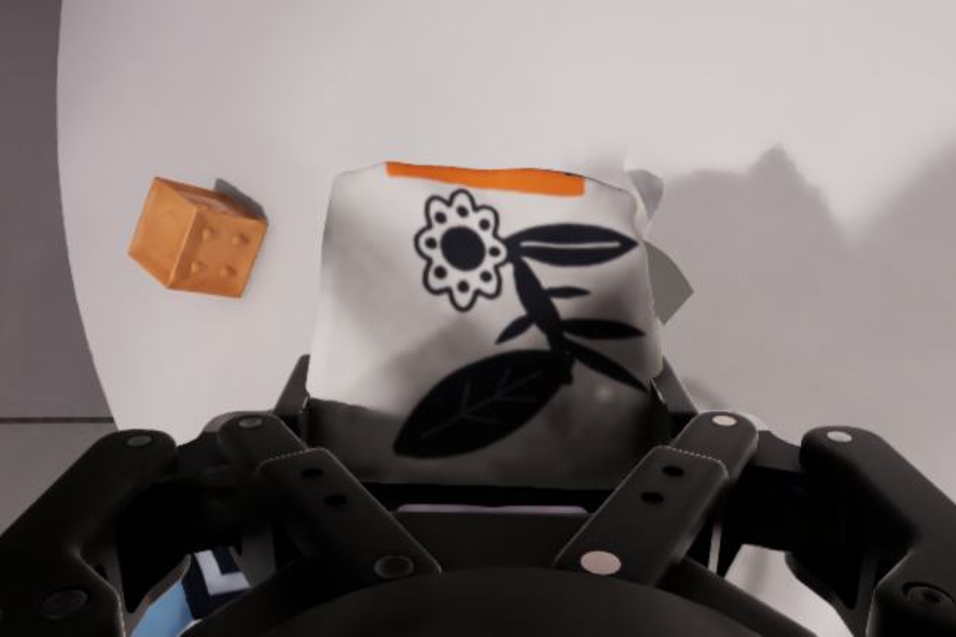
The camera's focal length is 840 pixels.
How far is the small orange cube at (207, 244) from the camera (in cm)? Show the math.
True span ≈ 7.4 cm
Endpoints: (138, 220), (253, 261)
Span in the image = √((253 - 138)² + (261 - 220)²) = 122 px
Distance from the camera = focal length · true span / span in the image = 840 · 7.4 / 122 = 51.0 cm
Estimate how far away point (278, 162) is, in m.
0.531
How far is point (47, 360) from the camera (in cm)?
120.9
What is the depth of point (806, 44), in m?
0.336
